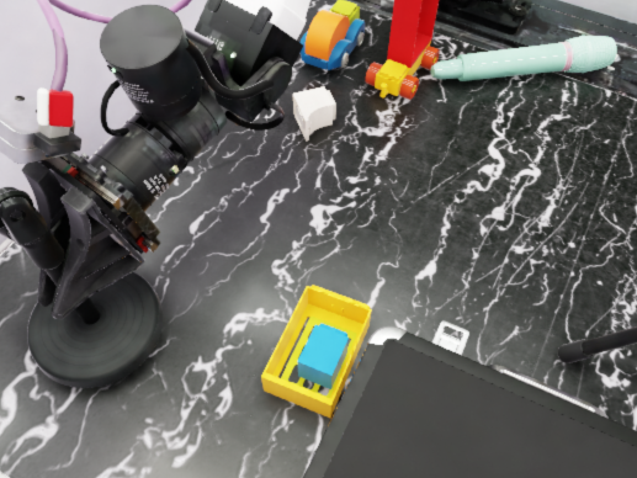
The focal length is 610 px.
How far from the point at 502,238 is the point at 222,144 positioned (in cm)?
32.9

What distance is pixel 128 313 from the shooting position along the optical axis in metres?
0.54

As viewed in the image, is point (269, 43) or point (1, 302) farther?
point (1, 302)

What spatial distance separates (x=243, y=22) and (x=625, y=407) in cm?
46.0

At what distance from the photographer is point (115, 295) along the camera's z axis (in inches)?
21.68

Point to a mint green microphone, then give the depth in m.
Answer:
(593, 47), 0.749 m

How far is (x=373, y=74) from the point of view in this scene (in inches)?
29.10

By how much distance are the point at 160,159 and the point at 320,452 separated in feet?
0.82

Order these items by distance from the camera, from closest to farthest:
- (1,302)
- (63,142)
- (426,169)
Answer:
1. (63,142)
2. (1,302)
3. (426,169)

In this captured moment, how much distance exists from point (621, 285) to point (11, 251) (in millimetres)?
610

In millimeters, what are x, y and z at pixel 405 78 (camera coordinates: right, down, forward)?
(105, -193, 729)

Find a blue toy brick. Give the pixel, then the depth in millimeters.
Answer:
(323,338), 523 millimeters

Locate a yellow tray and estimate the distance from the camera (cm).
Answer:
[350, 320], 56.9 cm

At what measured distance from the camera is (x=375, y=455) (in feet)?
1.44

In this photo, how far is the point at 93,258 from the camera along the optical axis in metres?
0.48

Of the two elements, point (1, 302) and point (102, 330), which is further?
point (1, 302)

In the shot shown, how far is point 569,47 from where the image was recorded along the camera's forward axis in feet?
2.47

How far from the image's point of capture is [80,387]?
51.9 cm

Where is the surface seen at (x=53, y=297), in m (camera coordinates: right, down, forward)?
(-0.215, 0.047, 0.494)

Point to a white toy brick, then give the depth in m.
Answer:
[318,102], 0.696 m

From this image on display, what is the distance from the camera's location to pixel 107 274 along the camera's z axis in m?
0.50
